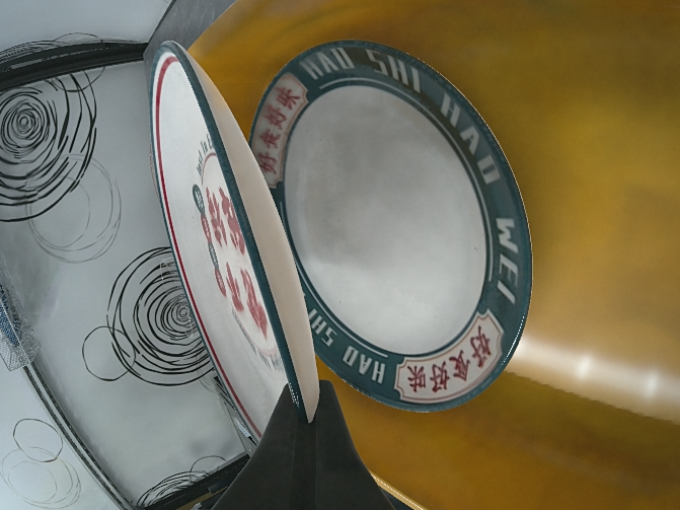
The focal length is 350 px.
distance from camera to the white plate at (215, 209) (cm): 16.2
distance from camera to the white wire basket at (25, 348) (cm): 41.0
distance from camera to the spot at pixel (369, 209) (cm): 18.2
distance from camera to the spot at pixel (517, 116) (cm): 12.5
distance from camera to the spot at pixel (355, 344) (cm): 22.4
